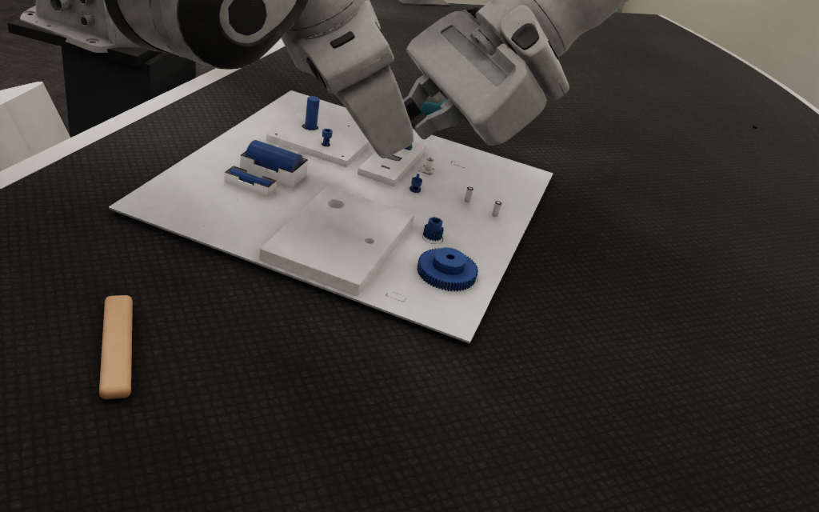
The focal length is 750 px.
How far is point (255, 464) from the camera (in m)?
0.533
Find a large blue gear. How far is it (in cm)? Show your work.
Pixel: (454, 269)
Edge pixels: (417, 263), (477, 275)
Apparent size = √((477 − 417)² + (275 − 263)²) = 61 px
Actual size ≈ 6.0 cm
Distance from the camera = focal length × actual size / apparent size = 750 × 6.0 / 61 = 73.8 cm
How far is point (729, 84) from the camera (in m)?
1.447
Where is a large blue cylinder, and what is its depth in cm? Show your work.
Pixel: (271, 160)
Edge pixels: (247, 149), (297, 166)
Apparent size = √((297 − 247)² + (166 − 149)²) = 53 px
Actual size ≈ 5.9 cm
Distance from the camera = focal length × actual size / apparent size = 750 × 5.9 / 53 = 83.5 cm
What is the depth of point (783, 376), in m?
0.719
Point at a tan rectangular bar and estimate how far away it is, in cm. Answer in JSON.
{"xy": [120, 368], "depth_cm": 56.9}
